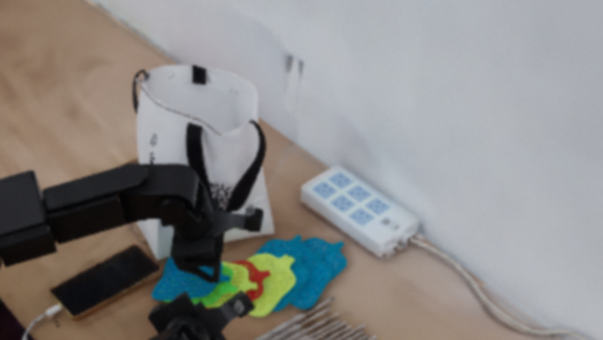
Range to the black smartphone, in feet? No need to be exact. 6
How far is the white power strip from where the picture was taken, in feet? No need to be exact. 6
